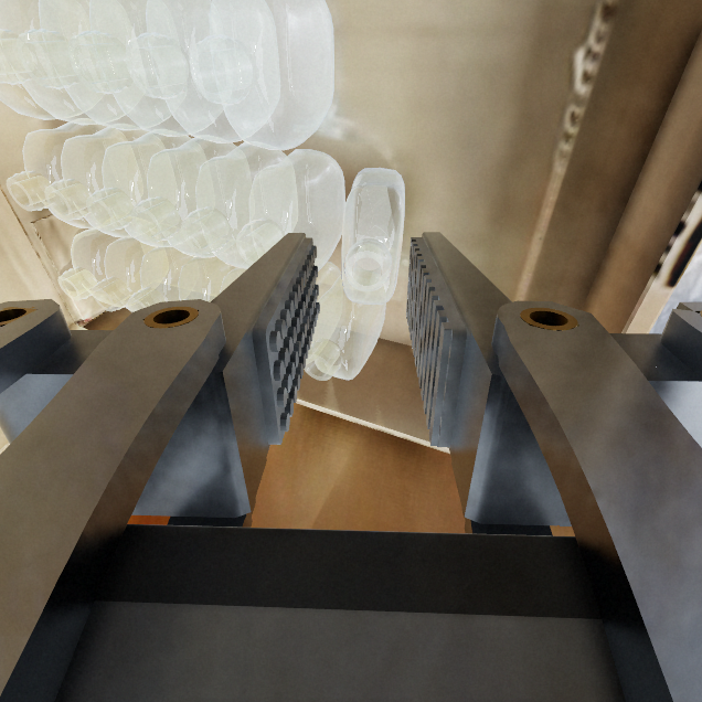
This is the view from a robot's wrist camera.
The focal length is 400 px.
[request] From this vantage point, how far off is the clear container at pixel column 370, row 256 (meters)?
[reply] Approximately 0.102 meters.
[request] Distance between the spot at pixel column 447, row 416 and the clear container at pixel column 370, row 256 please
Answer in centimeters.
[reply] About 5.3 centimeters.
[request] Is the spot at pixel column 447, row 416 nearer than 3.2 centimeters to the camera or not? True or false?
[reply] False.
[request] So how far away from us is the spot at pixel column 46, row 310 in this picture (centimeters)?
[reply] Roughly 4.9 centimeters.
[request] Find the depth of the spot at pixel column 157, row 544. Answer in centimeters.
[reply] Around 2.6 centimeters.
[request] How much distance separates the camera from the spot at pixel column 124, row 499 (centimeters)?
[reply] 2.7 centimeters or so.
